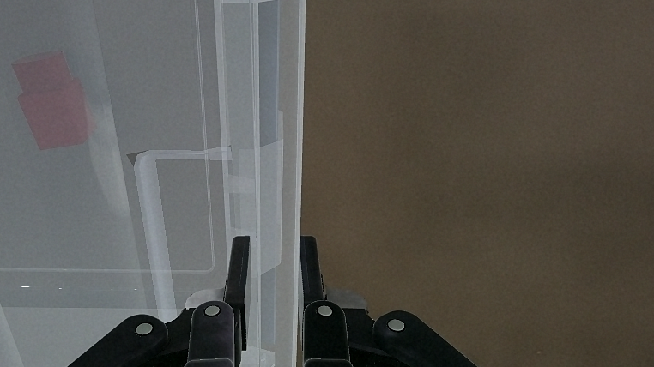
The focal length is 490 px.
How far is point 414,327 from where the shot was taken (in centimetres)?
13.3

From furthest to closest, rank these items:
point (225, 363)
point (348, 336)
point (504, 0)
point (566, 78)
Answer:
point (566, 78) → point (504, 0) → point (348, 336) → point (225, 363)

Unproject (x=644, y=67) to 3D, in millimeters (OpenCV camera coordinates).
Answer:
(219, -79, 372)

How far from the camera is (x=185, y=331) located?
0.133 m

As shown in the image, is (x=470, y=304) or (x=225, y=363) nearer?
(x=225, y=363)

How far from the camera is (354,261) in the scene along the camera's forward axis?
429 millimetres

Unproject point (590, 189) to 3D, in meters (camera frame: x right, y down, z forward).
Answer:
(0.208, 0.006, 0.415)

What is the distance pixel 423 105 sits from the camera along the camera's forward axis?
14.56 inches

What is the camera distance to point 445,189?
0.403 meters

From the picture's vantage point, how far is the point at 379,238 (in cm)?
42.0

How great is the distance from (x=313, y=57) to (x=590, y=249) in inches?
11.53

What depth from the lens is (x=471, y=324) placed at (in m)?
0.474

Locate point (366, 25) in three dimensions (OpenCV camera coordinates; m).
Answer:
(0.025, -0.105, 0.340)

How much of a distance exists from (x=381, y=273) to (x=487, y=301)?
0.352ft

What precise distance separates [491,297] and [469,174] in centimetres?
13.3

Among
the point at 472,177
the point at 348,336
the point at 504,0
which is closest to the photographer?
the point at 348,336

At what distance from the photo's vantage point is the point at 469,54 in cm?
35.6

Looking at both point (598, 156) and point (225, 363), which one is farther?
point (598, 156)

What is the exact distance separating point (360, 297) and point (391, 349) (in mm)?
26

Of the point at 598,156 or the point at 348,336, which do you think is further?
the point at 598,156

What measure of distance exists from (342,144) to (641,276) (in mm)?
304

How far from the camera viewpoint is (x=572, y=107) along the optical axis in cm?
38.2

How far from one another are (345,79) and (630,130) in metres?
0.219
